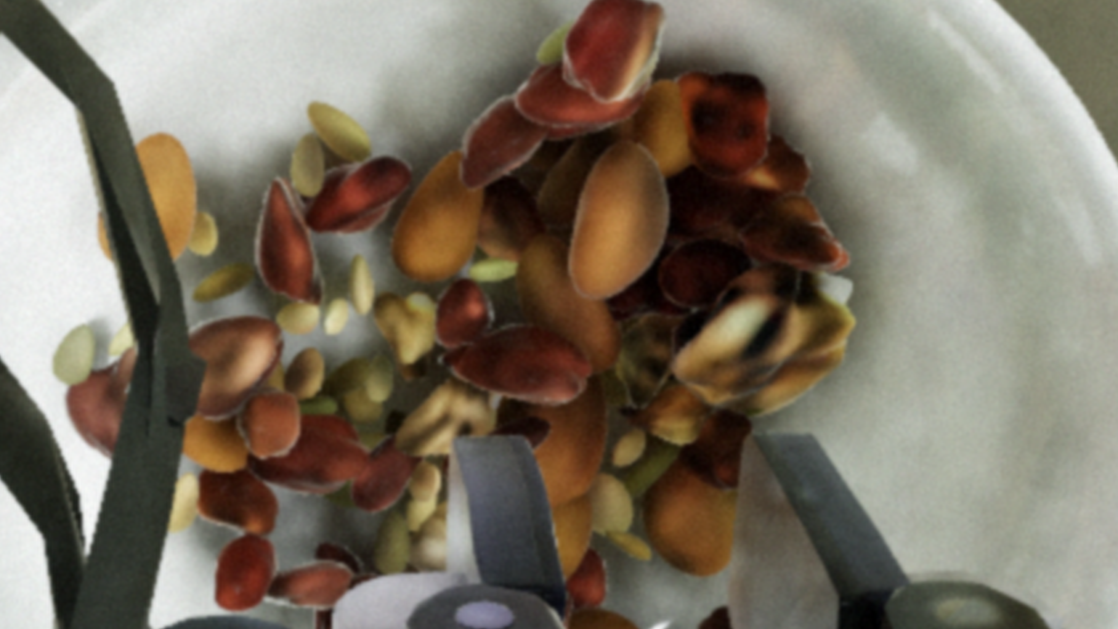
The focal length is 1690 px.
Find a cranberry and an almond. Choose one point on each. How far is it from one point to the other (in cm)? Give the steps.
Cranberry: pixel (734, 173), depth ≈ 23.5 cm
Almond: pixel (420, 240), depth ≈ 24.5 cm
Difference in the image plane ≈ 4.4 cm
Depth difference = 24.5 − 23.5 = 1.0 cm
Straight-line distance = √(difference in the image plane² + depth difference²) = √(4.4² + 1.0²) = 4.5 cm
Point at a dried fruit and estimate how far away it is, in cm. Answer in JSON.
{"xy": [394, 463], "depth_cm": 25.3}
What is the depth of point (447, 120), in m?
0.243
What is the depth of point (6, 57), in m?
0.185
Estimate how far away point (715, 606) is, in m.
0.267
